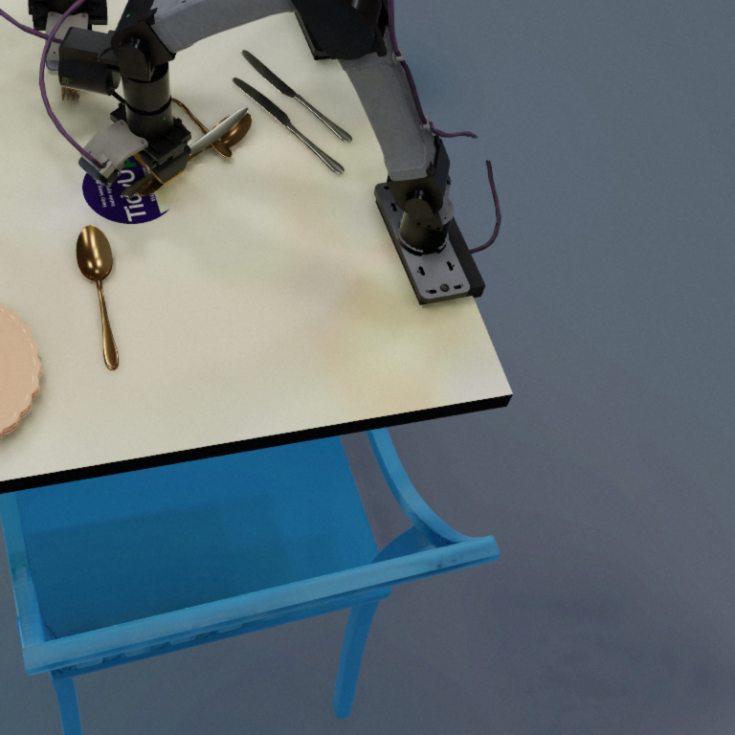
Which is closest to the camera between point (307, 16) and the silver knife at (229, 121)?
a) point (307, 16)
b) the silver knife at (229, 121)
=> a
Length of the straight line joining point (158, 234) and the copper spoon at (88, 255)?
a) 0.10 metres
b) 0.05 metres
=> a
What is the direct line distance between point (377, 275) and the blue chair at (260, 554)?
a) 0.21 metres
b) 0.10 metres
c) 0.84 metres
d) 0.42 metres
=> d
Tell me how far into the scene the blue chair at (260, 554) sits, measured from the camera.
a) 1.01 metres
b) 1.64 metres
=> b
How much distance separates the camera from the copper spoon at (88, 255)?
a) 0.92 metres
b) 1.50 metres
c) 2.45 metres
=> b
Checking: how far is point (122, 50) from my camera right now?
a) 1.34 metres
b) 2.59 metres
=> a
